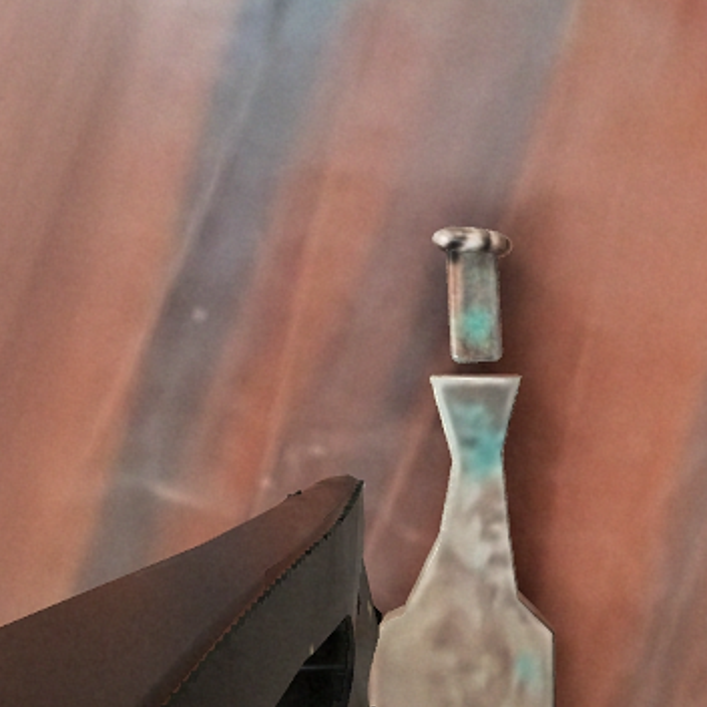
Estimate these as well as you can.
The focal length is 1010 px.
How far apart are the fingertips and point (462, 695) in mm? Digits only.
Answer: 61
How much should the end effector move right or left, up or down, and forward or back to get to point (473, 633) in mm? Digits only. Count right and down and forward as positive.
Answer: (-8, 40, 37)
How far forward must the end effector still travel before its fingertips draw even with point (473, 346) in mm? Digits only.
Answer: 50
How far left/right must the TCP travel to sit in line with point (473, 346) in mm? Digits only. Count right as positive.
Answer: -8
